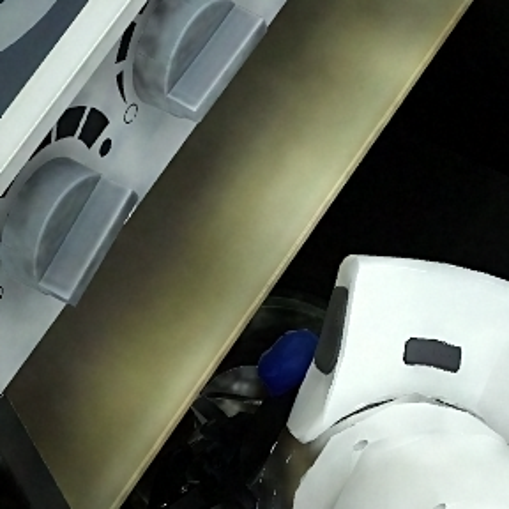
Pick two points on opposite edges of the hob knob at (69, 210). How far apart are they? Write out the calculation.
True span ~ 3.9 cm
Endpoints: (29, 288), (92, 169)
Span in the image = sqrt((92 - 29)**2 + (288 - 169)**2) = 135 px
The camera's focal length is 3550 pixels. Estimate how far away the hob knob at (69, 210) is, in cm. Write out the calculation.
Depth = focal length * true span / span in the image = 3550 * 3.9 / 135 = 102.6 cm
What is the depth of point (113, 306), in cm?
127.8
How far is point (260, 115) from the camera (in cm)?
131.0
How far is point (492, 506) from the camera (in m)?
1.105
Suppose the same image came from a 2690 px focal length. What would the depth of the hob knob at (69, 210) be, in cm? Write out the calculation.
Depth = focal length * true span / span in the image = 2690 * 3.9 / 135 = 77.7 cm
